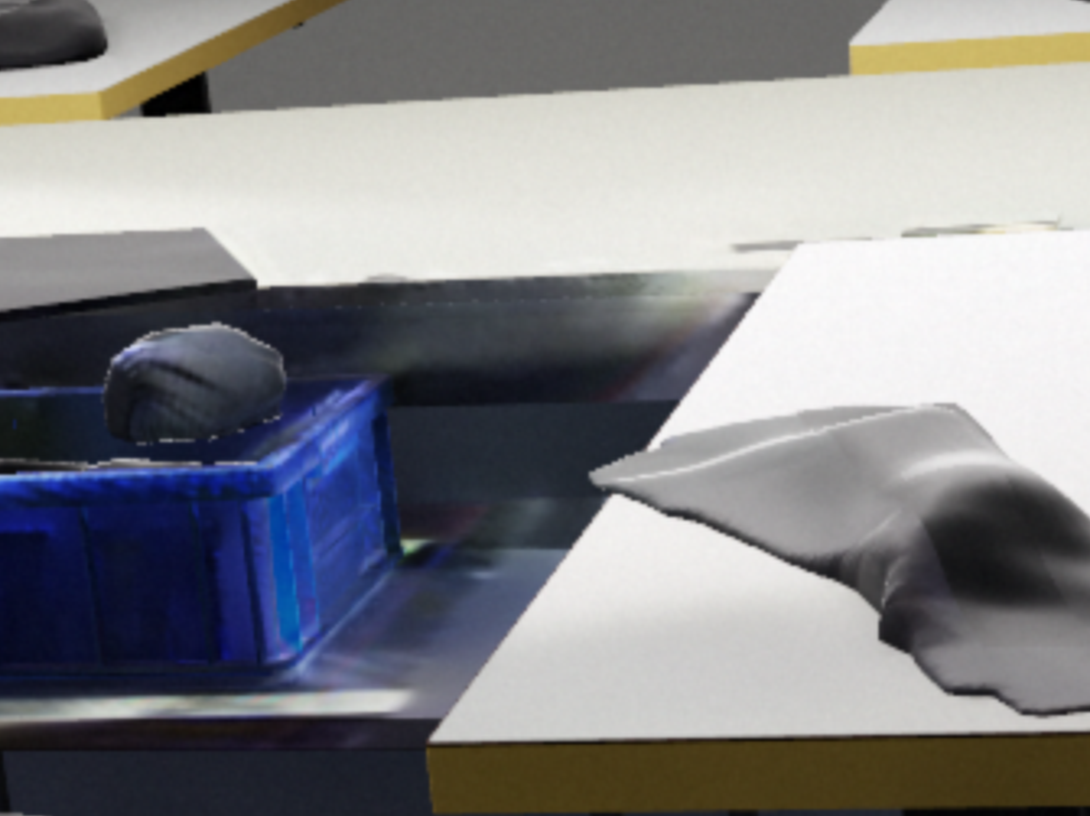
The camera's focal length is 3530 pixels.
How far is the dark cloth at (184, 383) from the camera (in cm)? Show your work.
Physical span ≈ 15.3 cm
Opposite edges: (104, 392), (282, 374)
Apparent span = sqrt((282 - 104)^2 + (392 - 374)^2) = 179 px
Depth = focal length * physical span / apparent span = 3530 * 15.3 / 179 = 301.7 cm
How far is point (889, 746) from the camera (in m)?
1.697
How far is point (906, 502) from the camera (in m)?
1.926
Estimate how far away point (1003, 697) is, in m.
1.725
